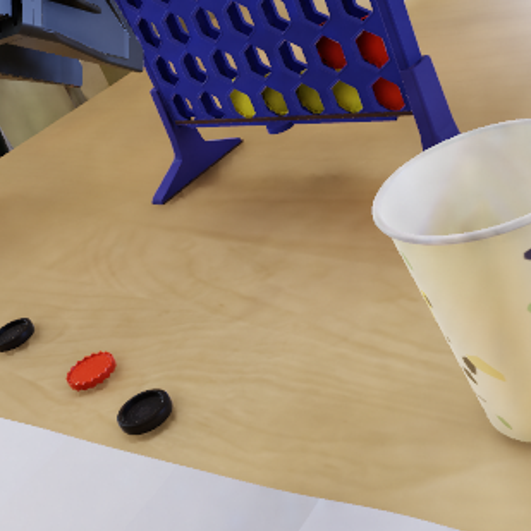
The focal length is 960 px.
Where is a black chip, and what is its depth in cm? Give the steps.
Position in the image: (134, 411)
Edge pixels: (118, 425), (171, 398)
Size in pixels = √((171 − 118)² + (425 − 398)²) = 59 px
Physical size ≈ 3.2 cm
Depth = focal length × physical size ÷ size in pixels = 960 × 3.2 ÷ 59 = 52.1 cm
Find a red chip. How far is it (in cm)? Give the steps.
Position in the image: (100, 370)
Edge pixels: (68, 384), (113, 357)
Size in pixels = √((113 − 68)² + (384 − 357)²) = 52 px
Physical size ≈ 3.1 cm
Depth = focal length × physical size ÷ size in pixels = 960 × 3.1 ÷ 52 = 57.2 cm
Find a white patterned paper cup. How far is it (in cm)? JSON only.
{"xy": [518, 272], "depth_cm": 34.4}
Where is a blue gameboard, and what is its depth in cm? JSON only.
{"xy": [280, 57], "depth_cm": 65.4}
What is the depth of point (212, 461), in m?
0.48
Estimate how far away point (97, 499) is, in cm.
48.7
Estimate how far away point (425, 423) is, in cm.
43.8
